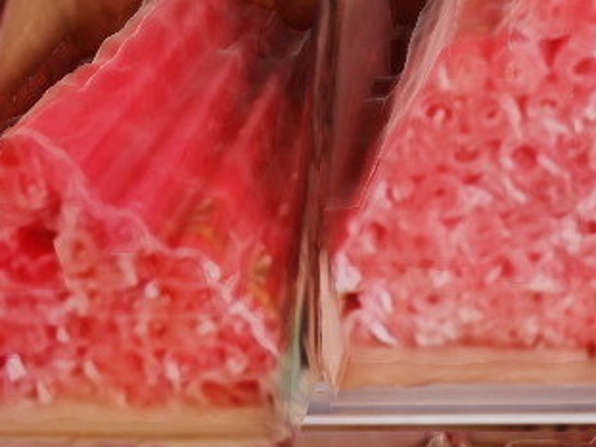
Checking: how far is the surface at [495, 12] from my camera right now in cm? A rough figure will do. About 57 cm
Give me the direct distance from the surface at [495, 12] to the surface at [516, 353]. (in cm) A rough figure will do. About 19 cm
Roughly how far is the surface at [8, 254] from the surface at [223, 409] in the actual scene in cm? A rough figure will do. About 14 cm
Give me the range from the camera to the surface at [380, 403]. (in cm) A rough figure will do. About 62 cm
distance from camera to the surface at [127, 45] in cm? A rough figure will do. About 69 cm
